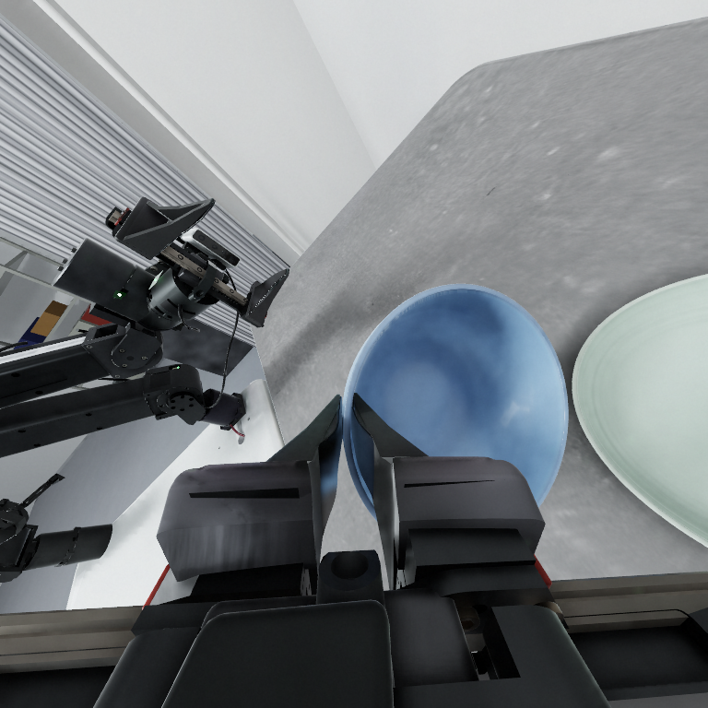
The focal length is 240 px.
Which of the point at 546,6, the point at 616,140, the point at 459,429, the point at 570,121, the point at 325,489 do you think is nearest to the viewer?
the point at 325,489

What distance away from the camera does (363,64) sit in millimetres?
744

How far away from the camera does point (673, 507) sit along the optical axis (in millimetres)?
157

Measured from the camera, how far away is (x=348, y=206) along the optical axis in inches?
22.10

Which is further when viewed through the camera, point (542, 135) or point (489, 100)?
point (489, 100)

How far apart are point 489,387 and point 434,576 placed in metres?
0.15

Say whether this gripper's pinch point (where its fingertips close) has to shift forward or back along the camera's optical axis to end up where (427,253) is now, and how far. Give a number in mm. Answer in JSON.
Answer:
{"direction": "forward", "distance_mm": 245}

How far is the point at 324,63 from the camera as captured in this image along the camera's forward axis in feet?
2.93

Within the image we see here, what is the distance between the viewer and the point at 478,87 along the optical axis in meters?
0.46

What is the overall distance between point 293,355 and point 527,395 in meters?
0.39

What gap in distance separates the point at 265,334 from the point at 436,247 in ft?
1.31

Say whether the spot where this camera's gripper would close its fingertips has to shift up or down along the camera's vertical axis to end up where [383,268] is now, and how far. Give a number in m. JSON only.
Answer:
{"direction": "up", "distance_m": 0.177}

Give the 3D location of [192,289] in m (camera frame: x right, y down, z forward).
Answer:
(-0.185, -0.074, 0.270)

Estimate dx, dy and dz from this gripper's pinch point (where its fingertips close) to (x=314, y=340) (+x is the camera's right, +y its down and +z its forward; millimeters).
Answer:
(-71, -52, 316)

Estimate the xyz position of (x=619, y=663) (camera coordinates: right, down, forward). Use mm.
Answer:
(50, 58, 44)

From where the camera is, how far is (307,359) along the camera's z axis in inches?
17.11

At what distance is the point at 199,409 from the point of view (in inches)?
15.70

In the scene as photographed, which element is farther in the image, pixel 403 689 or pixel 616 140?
pixel 616 140

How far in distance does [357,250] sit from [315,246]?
5.92 inches

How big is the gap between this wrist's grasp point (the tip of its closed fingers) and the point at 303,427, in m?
0.28

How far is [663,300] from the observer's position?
19.2 centimetres

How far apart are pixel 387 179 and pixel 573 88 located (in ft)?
0.98

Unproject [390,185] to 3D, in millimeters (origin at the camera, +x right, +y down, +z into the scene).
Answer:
(77, -356, 500)

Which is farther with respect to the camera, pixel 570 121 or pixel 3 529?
pixel 3 529

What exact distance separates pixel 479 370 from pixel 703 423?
16.1cm

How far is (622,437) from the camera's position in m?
0.18

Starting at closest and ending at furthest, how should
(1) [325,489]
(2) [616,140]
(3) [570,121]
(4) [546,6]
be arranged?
(1) [325,489] < (2) [616,140] < (3) [570,121] < (4) [546,6]
